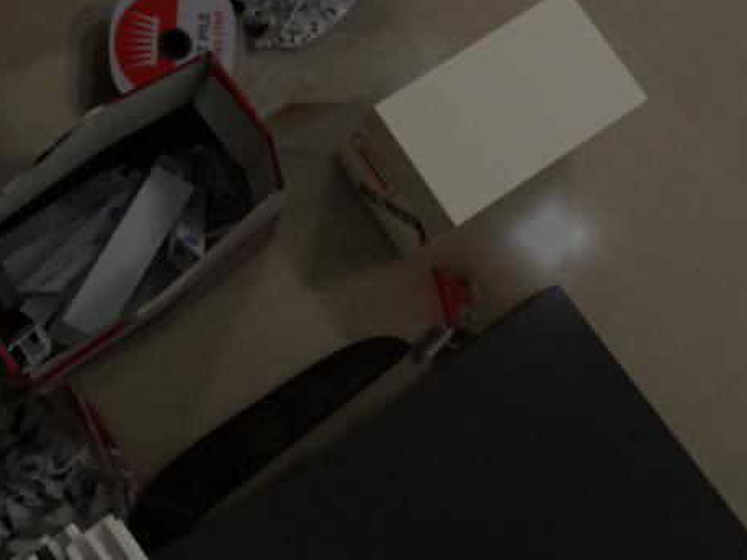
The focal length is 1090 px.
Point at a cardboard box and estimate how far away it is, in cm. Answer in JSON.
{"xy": [442, 149], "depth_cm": 201.8}
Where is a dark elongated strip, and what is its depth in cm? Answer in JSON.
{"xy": [236, 444], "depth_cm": 210.4}
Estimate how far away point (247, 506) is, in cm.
207.2
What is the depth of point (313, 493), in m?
2.091
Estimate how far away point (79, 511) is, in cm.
207.7
